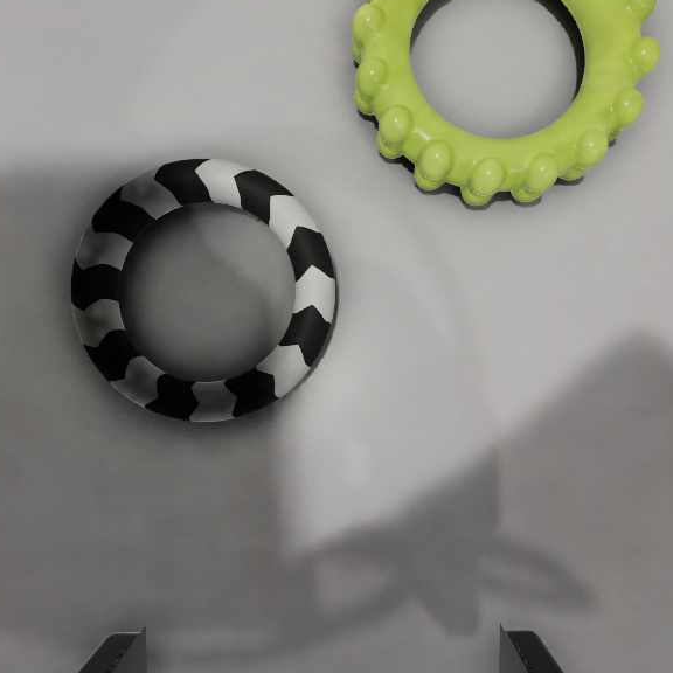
[request] How far does pixel 480,554 lie from the point of view of this shot?
1) 6.9 inches
2) 12.8 inches
3) 3.7 inches
4) 23.7 inches
[reply] 3
[request] What depth does the camera see pixel 524,124 at?
1) 2.3 inches
2) 7.3 inches
3) 1.3 inches
4) 4.1 inches
[reply] 4
[request] At what distance from the camera does pixel 95,256 appear?
1) 3.6 inches
2) 7.6 inches
[reply] 1
[request] Say the depth of pixel 583,261.
1) 2.3 inches
2) 3.9 inches
[reply] 2
[request] Distance of pixel 213,145 from the lens?
1) 4.1 inches
2) 2.9 inches
[reply] 1
